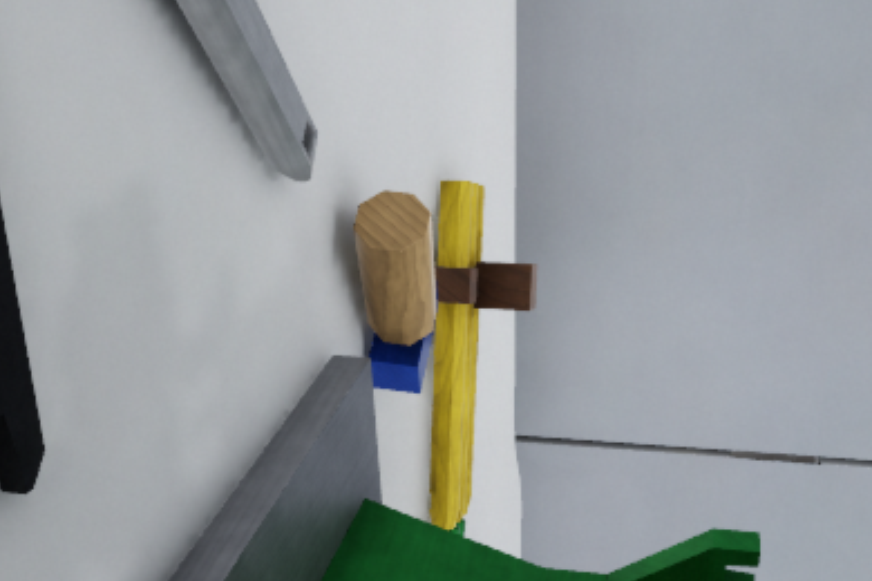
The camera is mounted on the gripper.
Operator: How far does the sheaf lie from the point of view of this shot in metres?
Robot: 0.37 m
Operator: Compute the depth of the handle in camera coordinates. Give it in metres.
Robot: 0.30 m
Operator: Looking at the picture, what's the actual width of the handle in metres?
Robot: 0.02 m
